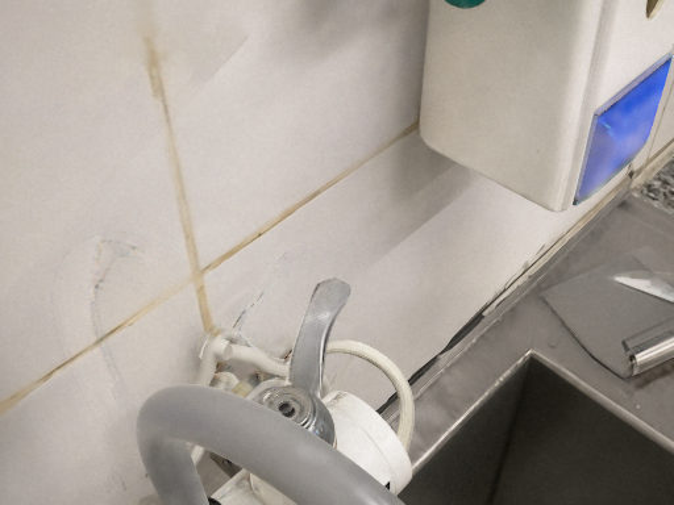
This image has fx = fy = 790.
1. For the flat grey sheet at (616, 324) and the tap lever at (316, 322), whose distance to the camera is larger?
flat grey sheet
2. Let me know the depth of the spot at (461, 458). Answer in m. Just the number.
0.727
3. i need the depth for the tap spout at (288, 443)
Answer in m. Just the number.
0.201
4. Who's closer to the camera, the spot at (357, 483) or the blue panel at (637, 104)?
spot at (357, 483)
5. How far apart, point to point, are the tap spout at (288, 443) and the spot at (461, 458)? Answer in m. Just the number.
0.559
